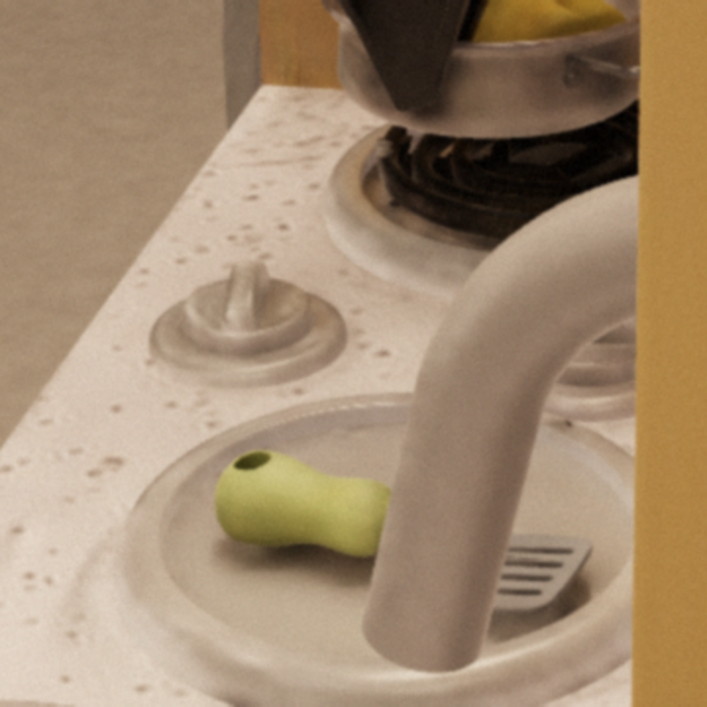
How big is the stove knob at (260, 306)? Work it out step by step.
Real size ≈ 3.5 cm
Edges: (182, 306), (311, 306)
Apparent size = 311 - 182 = 129 px
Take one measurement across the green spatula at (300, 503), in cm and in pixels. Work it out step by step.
Real size ≈ 1.9 cm
Edges: (291, 543), (309, 465)
Apparent size = √((309 - 291)² + (543 - 465)²) = 80 px
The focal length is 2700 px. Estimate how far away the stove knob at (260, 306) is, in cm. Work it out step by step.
Depth = focal length × real size / apparent size = 2700 × 3.5 / 129 = 73.3 cm
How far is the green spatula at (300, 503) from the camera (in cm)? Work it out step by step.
Depth = focal length × real size / apparent size = 2700 × 1.9 / 80 = 64.1 cm
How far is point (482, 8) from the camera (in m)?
0.739
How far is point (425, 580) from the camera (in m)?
0.389
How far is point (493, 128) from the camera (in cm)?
75.1
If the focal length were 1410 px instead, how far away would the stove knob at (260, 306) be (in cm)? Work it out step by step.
Depth = focal length × real size / apparent size = 1410 × 3.5 / 129 = 38.3 cm
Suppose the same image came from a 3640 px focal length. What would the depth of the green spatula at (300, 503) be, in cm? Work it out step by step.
Depth = focal length × real size / apparent size = 3640 × 1.9 / 80 = 86.5 cm
